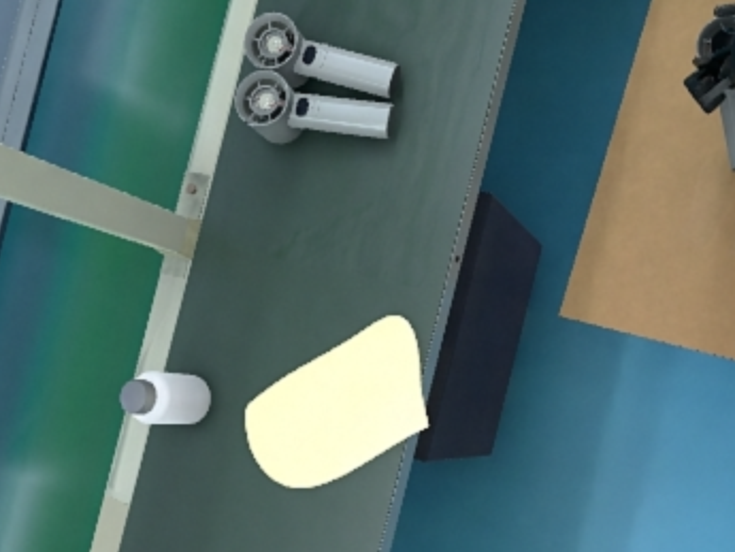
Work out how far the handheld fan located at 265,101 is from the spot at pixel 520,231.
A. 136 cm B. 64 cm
B
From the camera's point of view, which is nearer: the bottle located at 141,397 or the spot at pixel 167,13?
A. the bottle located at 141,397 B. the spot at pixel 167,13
A
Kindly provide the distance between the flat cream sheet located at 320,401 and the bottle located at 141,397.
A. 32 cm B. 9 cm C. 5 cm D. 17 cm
D
